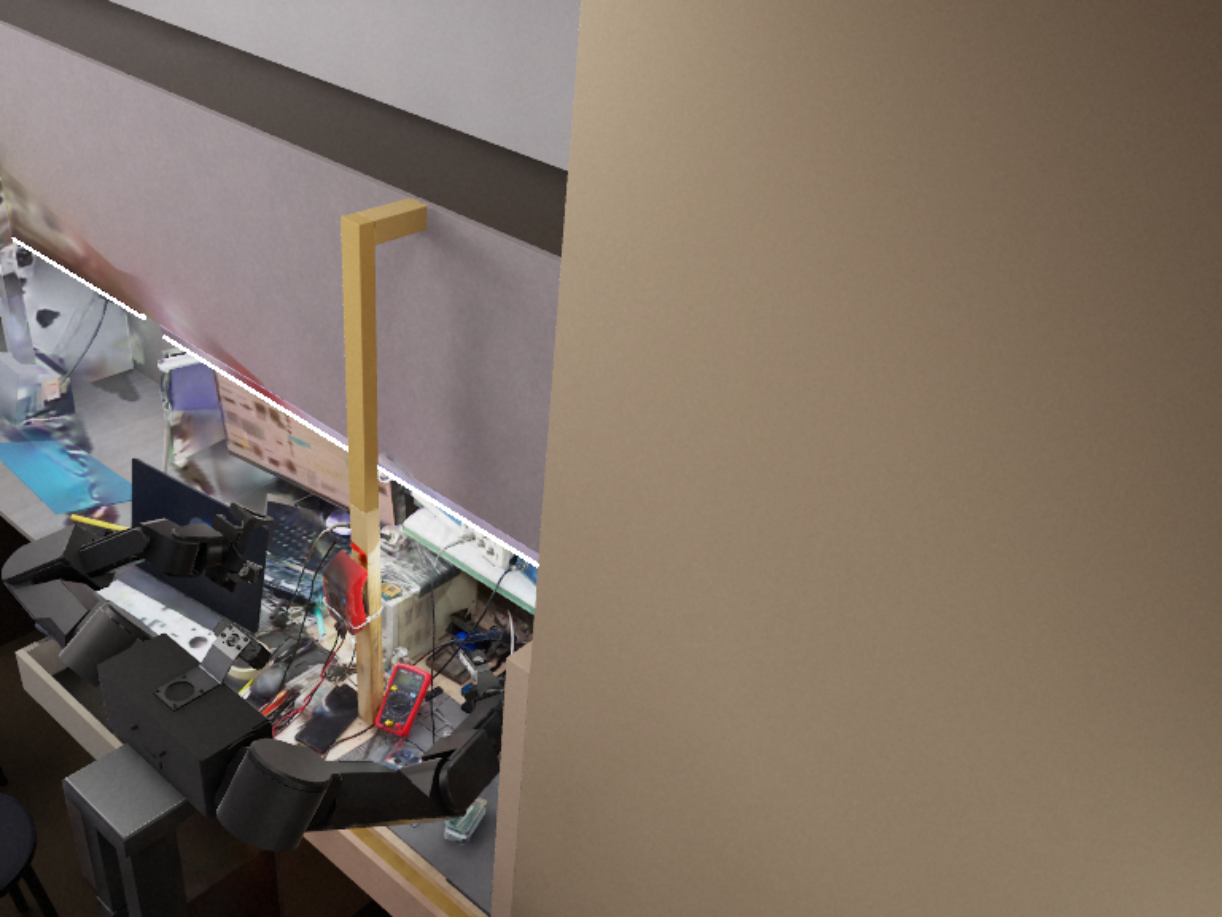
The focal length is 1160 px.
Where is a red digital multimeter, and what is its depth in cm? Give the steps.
Location: (403, 685)
Endpoints: (388, 731), (415, 667)
Apparent size = sqrt((415 - 388)^2 + (731 - 667)^2) = 69 px
True size ≈ 13.2 cm
Depth = focal length * true size / apparent size = 1160 * 13.2 / 69 = 221.9 cm
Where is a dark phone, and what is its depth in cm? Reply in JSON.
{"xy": [323, 739], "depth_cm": 224.9}
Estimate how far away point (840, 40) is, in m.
0.872
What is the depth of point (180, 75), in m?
2.309
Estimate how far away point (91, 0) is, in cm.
276.3
